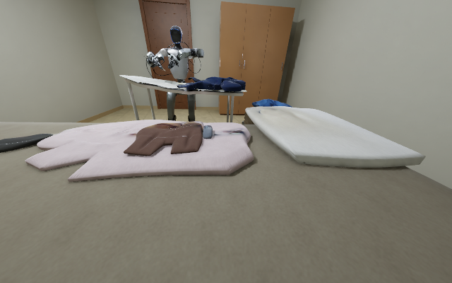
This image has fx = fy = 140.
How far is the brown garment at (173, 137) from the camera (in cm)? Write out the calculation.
Real size ≈ 31.3 cm
Edge pixels: (135, 140), (202, 136)
Size in pixels = √((202 - 135)² + (140 - 136)²) = 67 px
Depth = focal length × real size / size in pixels = 140 × 31.3 / 67 = 65.4 cm
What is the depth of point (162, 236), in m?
0.333
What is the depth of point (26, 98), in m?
1.664
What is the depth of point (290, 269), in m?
0.285
